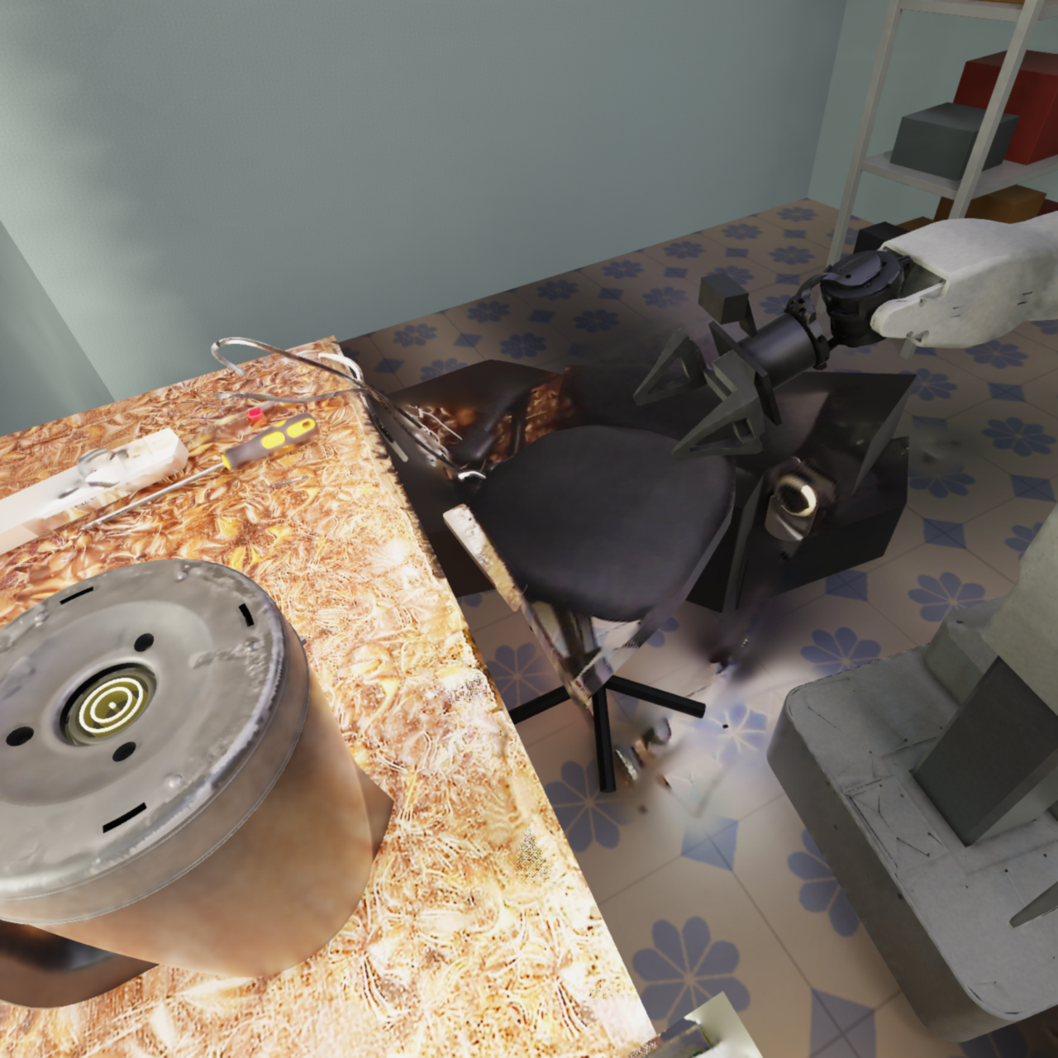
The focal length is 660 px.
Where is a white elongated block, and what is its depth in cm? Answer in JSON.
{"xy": [40, 503], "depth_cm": 65.0}
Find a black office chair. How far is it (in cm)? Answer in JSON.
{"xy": [606, 490], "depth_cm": 113.2}
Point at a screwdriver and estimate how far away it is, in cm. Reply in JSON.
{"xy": [259, 447], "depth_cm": 69.6}
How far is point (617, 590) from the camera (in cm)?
94.6
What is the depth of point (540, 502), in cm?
114.4
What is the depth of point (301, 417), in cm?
71.0
